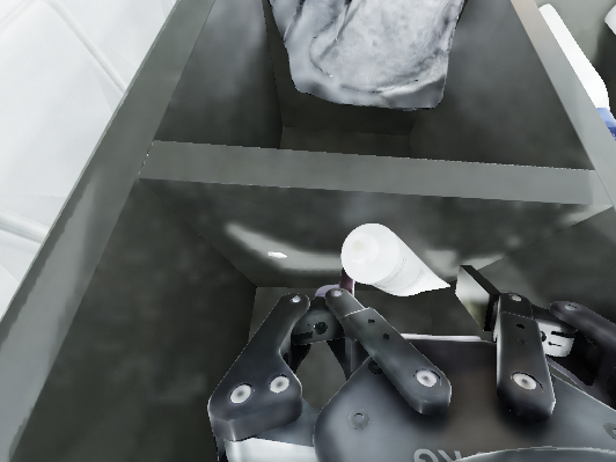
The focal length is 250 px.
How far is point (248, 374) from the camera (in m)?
0.072
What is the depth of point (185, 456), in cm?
14.0
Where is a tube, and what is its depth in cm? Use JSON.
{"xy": [372, 253], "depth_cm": 10.8}
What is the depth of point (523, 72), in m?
0.158
